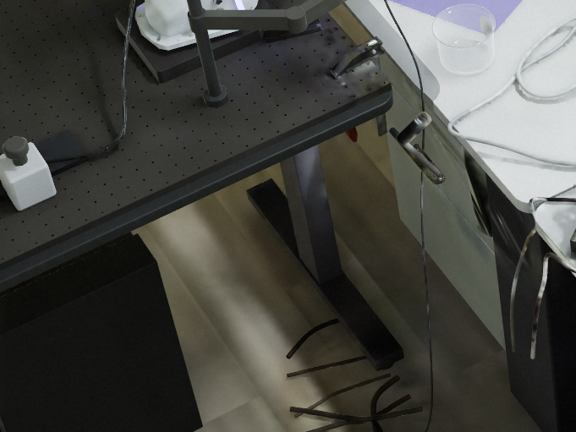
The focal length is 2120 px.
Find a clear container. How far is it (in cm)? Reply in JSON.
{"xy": [474, 47], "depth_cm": 368.6}
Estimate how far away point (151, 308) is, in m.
3.876
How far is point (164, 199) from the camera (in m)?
3.545
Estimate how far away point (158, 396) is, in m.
4.022
